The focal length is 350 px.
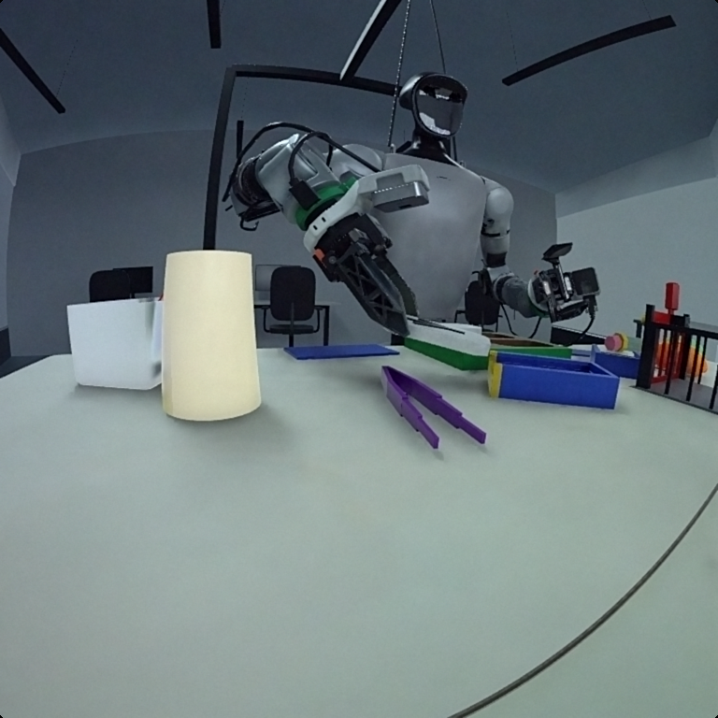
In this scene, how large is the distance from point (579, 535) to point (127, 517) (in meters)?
0.145

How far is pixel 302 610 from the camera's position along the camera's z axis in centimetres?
6.5

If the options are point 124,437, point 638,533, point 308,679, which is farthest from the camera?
point 124,437

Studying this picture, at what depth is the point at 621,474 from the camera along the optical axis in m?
0.120

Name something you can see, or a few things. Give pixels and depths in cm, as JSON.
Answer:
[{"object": "blue box", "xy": [545, 385], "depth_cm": 22.4}, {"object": "tweezers", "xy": [427, 394], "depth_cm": 21.0}, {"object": "jail", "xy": [672, 383], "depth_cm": 27.8}]

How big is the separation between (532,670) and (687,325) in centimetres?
38.8

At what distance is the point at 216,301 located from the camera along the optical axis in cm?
16.5

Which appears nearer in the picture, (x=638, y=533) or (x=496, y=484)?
(x=638, y=533)

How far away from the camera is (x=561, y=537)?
0.287ft

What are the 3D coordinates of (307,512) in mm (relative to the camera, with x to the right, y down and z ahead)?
(-17, 50, 104)

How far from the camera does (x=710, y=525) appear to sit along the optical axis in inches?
2.81

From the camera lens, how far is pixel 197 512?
97 millimetres

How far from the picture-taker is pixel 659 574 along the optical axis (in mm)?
60

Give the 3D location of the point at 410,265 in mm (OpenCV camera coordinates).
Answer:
(86, -154, 559)

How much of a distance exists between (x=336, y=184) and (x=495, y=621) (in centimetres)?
31.1

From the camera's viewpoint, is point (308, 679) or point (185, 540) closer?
point (308, 679)

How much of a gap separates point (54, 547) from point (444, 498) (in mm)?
130

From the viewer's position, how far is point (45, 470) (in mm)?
98
